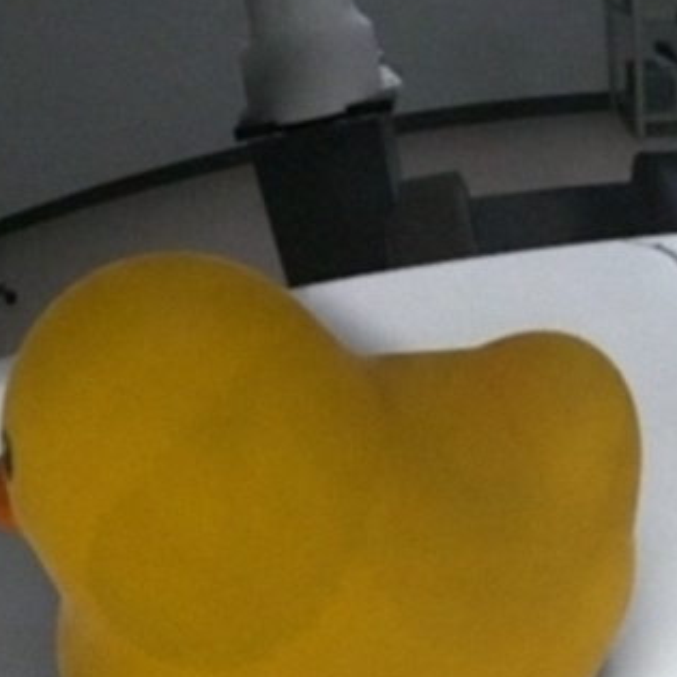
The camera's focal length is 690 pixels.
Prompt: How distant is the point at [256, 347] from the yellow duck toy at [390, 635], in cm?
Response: Roughly 3.2 centimetres.

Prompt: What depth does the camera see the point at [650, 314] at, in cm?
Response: Roughly 16.0 centimetres.

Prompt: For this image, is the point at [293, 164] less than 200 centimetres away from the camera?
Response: Yep.

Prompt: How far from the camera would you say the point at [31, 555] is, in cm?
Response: Roughly 14.3 centimetres.

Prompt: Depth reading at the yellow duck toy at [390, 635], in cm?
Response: Roughly 6.6 centimetres.

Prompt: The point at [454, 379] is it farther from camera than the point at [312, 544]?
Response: Yep.

